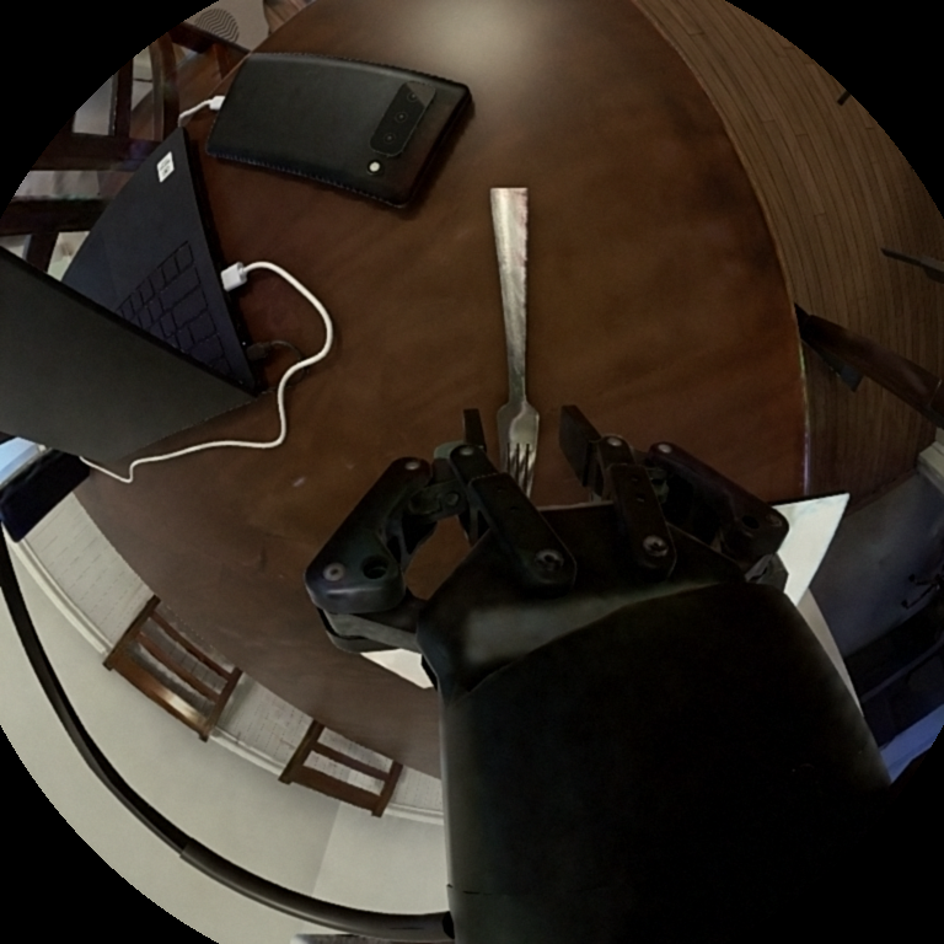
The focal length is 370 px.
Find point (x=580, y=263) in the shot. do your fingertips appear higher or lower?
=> lower
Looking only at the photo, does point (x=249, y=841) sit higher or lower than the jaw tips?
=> lower
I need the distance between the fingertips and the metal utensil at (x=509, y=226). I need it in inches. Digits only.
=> 4.2
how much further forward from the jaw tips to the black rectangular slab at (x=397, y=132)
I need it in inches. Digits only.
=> 2.0
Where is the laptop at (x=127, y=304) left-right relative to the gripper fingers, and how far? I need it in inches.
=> 12.1 to the left
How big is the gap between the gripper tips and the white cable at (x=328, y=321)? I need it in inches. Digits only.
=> 5.1
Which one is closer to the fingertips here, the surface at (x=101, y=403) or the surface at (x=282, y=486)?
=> surface at (x=282, y=486)
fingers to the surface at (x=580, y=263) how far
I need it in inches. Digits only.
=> 3.8
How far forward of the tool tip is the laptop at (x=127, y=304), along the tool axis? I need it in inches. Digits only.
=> 4.3
